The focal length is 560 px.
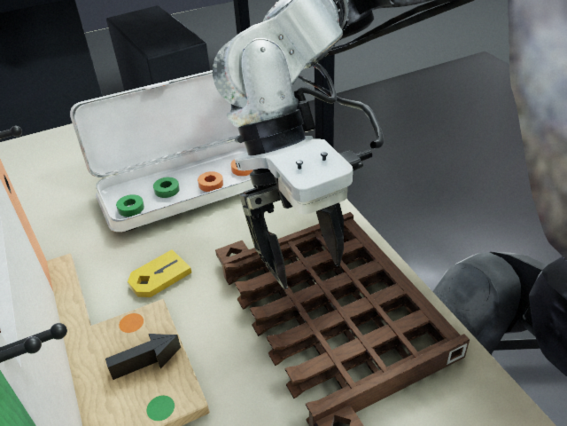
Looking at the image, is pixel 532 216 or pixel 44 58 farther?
pixel 532 216

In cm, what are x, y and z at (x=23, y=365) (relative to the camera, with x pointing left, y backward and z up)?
(13.9, -29.8, -8.1)

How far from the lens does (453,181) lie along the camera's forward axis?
1.905 meters

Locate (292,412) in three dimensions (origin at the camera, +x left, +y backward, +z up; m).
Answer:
(-0.007, -0.443, -0.158)

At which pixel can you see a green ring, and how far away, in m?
(169, 190), 0.647 m

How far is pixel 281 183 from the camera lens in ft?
1.351

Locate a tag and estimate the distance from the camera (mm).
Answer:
[165, 273], 554 mm

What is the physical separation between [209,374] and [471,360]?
222mm

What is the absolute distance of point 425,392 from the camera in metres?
0.450

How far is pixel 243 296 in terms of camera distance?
0.523 m

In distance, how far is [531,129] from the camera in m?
0.434

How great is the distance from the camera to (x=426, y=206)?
181.3 centimetres

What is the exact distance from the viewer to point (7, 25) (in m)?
1.511

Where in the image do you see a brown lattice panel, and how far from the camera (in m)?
(354,400), 0.427 m

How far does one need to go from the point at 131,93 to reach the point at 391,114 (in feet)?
5.728

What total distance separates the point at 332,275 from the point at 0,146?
0.509m

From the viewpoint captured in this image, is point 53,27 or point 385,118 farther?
point 385,118

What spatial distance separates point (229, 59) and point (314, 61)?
73 millimetres

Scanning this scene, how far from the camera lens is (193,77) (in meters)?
0.675

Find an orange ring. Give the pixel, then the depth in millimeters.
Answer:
[207, 185], 652 millimeters

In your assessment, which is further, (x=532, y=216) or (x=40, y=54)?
(x=532, y=216)
